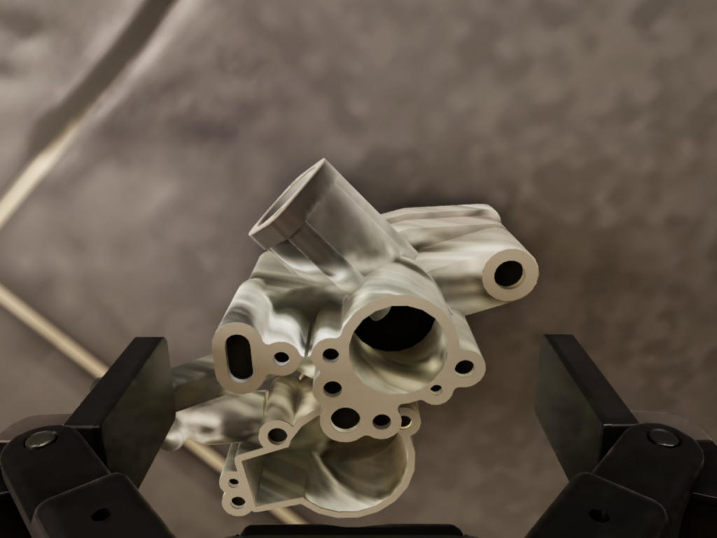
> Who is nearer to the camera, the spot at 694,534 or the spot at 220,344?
The spot at 694,534.
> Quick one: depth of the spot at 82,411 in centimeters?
11 cm.
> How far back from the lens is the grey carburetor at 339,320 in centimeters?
15 cm.
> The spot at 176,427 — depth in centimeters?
18 cm.
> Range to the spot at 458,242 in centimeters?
18 cm.
